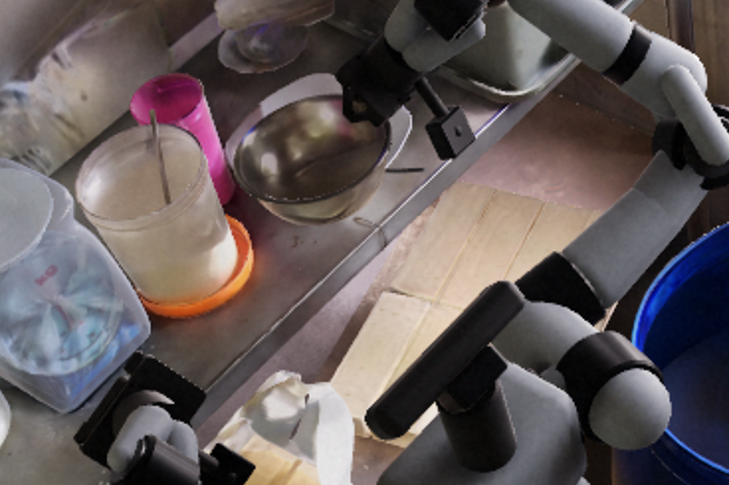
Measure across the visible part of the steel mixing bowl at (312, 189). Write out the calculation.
Physical size ≈ 14.9 cm
Opposite edges: (253, 124), (377, 191)
Size in pixels = √((377 − 253)² + (191 − 124)²) = 141 px
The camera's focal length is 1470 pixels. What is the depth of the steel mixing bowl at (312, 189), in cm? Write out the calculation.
Depth = focal length × physical size / size in pixels = 1470 × 14.9 / 141 = 155.3 cm
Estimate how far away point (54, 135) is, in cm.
177.1
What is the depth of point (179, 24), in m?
1.85
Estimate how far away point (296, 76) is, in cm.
184.4
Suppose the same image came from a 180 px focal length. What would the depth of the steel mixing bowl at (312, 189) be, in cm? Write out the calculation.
Depth = focal length × physical size / size in pixels = 180 × 14.9 / 141 = 19.0 cm
